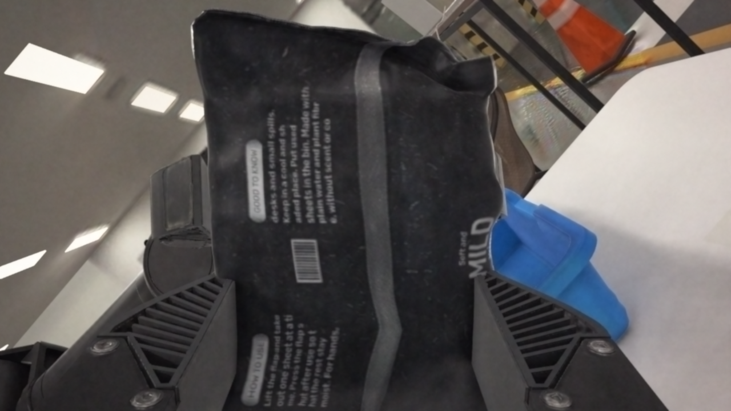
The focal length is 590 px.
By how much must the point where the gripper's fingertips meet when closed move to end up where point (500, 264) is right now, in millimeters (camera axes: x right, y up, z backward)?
(158, -40, -493)

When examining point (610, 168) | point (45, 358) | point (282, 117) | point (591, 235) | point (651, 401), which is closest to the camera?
point (651, 401)

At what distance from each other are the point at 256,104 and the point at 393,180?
0.042 metres

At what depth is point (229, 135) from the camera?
0.158 m

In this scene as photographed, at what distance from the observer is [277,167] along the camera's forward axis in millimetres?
157

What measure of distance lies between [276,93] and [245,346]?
0.230 ft

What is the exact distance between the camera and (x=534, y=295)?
0.500 ft

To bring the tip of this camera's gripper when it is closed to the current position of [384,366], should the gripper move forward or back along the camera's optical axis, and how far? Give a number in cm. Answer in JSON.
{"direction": "back", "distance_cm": 2.0}

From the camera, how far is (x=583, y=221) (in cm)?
58.8

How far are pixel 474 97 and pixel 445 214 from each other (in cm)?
3.5

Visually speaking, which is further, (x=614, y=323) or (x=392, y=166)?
(x=614, y=323)

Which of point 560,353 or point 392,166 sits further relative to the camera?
point 392,166

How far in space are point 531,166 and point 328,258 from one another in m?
1.838

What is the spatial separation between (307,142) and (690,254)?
1.179 feet

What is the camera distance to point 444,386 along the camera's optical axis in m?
0.166

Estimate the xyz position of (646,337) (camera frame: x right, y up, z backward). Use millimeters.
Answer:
(187, -88, -393)

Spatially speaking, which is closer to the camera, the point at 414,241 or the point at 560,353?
the point at 560,353

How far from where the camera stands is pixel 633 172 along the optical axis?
22.66 inches

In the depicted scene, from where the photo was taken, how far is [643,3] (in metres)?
1.713

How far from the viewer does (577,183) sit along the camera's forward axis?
66.8cm

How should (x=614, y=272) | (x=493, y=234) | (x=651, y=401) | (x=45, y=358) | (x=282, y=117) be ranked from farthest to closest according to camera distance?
(x=493, y=234)
(x=45, y=358)
(x=614, y=272)
(x=282, y=117)
(x=651, y=401)

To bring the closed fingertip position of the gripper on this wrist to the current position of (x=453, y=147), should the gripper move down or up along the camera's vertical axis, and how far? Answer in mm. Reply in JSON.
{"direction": "up", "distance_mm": 43}

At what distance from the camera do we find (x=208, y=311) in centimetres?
14.3

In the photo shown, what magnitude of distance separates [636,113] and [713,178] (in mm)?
230

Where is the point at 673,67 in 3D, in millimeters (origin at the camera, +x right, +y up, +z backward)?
(353, 158, -677)

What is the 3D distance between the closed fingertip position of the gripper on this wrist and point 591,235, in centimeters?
25.5

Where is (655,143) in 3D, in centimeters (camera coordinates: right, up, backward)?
(28.5, 6.1, -57.9)
